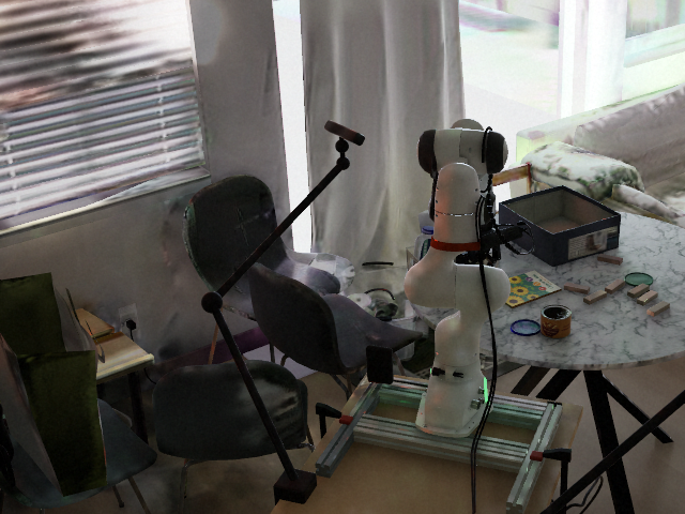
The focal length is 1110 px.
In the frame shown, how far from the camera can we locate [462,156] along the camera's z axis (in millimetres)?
2629

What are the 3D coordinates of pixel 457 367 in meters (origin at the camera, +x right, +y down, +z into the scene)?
(0.283, 0.273, 2.727)

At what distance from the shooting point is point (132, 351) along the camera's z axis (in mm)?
3772

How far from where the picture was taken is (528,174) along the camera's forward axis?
4.68 m

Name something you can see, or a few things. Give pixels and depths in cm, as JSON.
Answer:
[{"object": "bag", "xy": [51, 431], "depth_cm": 295.2}, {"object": "sunflower booklet", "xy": [537, 286], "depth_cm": 339.1}, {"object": "open can", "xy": [556, 327], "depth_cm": 310.9}, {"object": "chair", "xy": [313, 333], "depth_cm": 348.8}, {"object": "blue lid", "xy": [517, 328], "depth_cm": 318.6}]

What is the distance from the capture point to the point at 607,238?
3.57 meters

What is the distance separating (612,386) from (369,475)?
1.36 meters

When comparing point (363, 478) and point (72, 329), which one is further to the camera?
point (72, 329)

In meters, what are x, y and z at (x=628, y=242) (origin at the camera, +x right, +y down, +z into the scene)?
(0.942, -0.048, 3.643)

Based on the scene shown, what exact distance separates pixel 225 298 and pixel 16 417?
1.04m

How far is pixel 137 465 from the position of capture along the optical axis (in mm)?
3185

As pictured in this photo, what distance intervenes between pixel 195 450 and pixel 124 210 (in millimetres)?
1206

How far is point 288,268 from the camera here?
167.45 inches

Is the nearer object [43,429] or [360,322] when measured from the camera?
[43,429]

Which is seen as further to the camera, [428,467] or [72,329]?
[72,329]

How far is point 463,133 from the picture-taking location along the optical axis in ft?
8.68

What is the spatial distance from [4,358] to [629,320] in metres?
1.76

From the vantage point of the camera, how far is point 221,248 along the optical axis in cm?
421.2
